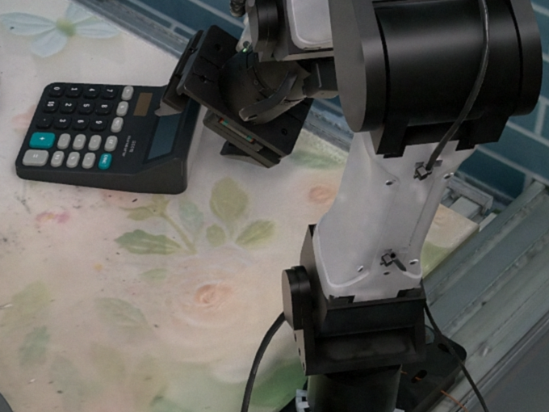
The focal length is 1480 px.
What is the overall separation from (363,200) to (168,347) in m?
0.312

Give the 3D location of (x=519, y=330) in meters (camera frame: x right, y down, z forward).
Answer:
(0.185, 0.094, 1.138)

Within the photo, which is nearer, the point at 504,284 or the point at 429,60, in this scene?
the point at 429,60

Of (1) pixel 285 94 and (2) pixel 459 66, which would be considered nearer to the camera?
(2) pixel 459 66

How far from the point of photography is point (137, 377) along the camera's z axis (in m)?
1.085

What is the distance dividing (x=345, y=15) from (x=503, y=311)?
0.460 meters

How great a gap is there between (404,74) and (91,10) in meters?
0.763

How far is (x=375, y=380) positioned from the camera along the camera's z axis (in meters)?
0.991

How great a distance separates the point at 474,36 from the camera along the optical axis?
73.4cm

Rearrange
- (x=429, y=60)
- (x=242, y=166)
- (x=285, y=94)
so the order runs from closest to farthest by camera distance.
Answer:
(x=429, y=60) < (x=285, y=94) < (x=242, y=166)

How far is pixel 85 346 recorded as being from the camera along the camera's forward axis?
1104 millimetres

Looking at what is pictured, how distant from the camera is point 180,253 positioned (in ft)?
3.875

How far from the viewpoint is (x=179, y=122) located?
4.067ft

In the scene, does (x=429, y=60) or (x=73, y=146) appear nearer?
(x=429, y=60)

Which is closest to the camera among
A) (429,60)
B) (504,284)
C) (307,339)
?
(429,60)

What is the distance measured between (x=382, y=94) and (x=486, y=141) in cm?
8.1

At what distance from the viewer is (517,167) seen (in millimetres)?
1268

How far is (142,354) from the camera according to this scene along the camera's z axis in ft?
3.615

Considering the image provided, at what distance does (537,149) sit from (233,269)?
0.276 metres

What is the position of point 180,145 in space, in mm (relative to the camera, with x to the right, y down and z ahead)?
(-77, -49, 1214)

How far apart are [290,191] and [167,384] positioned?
23.2 cm

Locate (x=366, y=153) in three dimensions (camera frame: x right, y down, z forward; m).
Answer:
(0.050, -0.028, 0.813)

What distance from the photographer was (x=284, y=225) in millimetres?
1210
